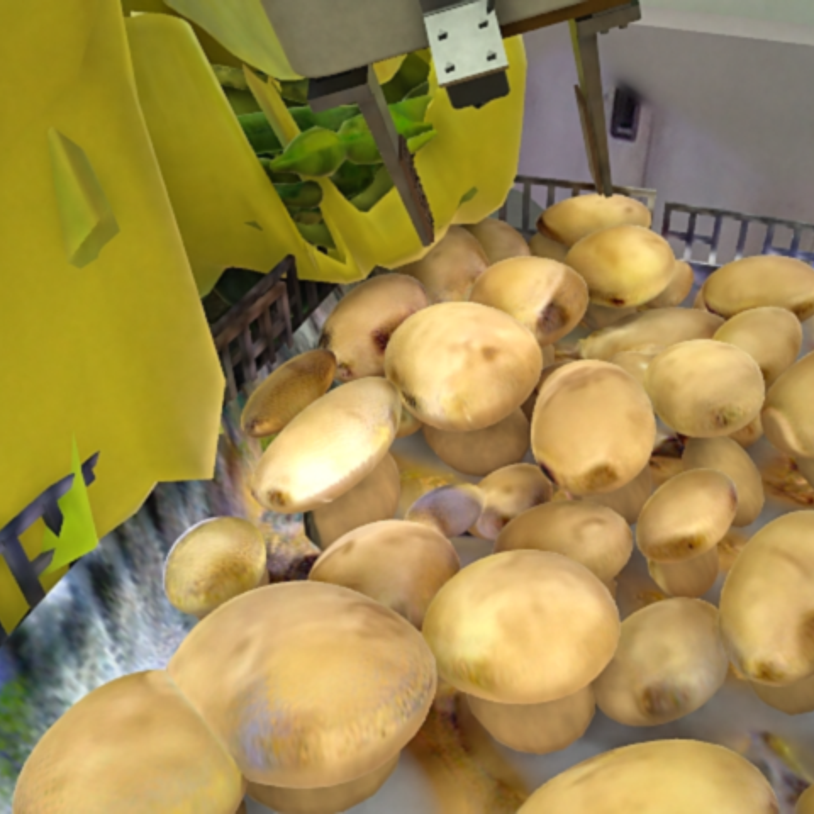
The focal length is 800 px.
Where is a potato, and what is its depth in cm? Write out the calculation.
Location: (580, 457)
Edge pixels: (531, 428), (656, 428)
Size in pixels = 656 − 531 = 125 px
Actual size ≈ 6.8 cm
Depth = focal length × actual size / size in pixels = 800 × 6.8 / 125 = 43.5 cm
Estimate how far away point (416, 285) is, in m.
0.566
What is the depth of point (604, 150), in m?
0.373
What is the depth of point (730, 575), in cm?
38.5
